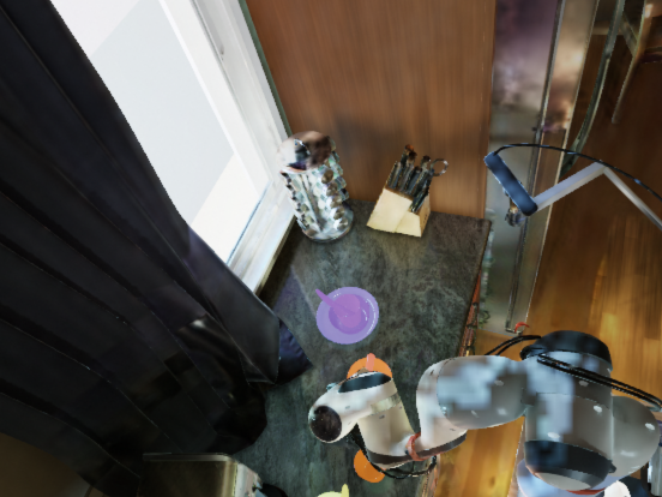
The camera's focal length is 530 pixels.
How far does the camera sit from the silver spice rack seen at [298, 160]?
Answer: 1.497 meters
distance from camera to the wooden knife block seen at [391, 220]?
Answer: 1.644 meters
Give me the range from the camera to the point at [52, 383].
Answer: 0.905 meters
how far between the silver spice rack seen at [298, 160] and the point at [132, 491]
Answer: 0.921 meters
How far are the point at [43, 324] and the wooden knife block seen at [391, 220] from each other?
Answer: 1.035 meters
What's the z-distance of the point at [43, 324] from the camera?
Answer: 0.883 meters
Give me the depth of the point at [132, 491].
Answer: 1.155 meters
